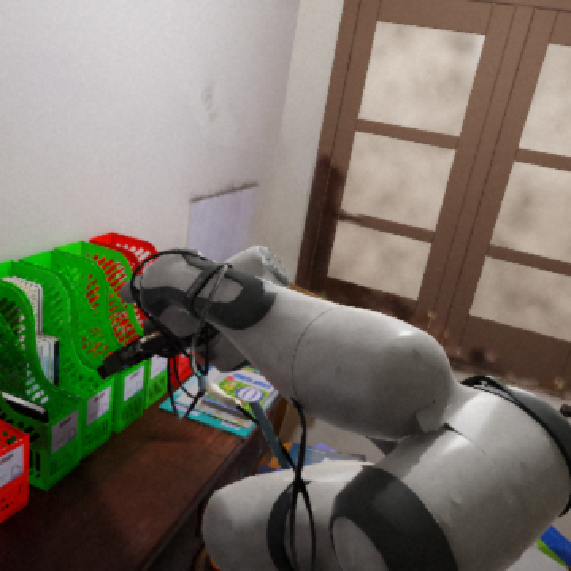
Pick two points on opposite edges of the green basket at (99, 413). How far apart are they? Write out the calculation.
Physical size ≈ 37.6 cm
Edge pixels: (8, 261), (109, 438)
Size in pixels = √((109 - 8)² + (438 - 261)²) = 204 px
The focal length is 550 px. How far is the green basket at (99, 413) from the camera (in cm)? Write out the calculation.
Distance = focal length × physical size / size in pixels = 550 × 37.6 / 204 = 101.4 cm
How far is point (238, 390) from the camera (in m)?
1.23
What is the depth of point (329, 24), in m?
1.97
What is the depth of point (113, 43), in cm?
113.9
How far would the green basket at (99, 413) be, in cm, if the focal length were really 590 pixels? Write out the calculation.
Distance = focal length × physical size / size in pixels = 590 × 37.6 / 204 = 108.7 cm
